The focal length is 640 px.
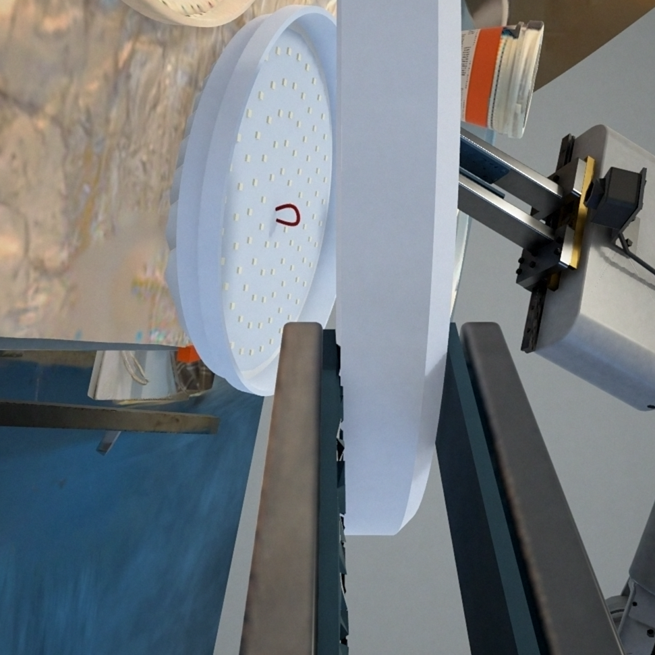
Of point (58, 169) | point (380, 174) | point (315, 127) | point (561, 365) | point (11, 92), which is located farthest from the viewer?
point (561, 365)

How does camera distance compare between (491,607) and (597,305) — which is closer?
(491,607)

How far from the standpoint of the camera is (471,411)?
0.08m

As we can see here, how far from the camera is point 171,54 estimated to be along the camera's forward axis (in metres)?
0.23

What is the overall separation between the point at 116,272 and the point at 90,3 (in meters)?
0.08

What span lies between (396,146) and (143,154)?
166 millimetres

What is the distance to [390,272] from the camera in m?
0.08

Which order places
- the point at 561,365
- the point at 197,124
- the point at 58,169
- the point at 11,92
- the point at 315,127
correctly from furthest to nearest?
1. the point at 561,365
2. the point at 315,127
3. the point at 197,124
4. the point at 58,169
5. the point at 11,92

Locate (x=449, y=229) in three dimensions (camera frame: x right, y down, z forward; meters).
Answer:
(0.016, -0.013, 0.085)

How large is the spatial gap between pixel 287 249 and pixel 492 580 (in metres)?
0.28

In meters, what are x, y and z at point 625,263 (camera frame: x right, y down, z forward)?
(0.172, -0.037, 0.366)

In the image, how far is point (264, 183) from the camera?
287 millimetres

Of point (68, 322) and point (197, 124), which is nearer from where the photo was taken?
point (68, 322)

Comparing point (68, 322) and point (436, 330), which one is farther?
point (68, 322)

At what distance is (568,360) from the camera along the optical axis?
35.9 centimetres

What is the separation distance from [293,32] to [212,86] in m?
0.08

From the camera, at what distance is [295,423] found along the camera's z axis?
0.08 m

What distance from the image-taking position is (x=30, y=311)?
186 millimetres

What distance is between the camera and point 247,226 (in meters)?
0.28

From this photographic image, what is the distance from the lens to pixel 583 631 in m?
0.06

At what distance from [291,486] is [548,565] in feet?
0.10

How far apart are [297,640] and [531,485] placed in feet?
0.10

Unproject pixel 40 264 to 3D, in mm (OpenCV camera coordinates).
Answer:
(-84, -19, 187)
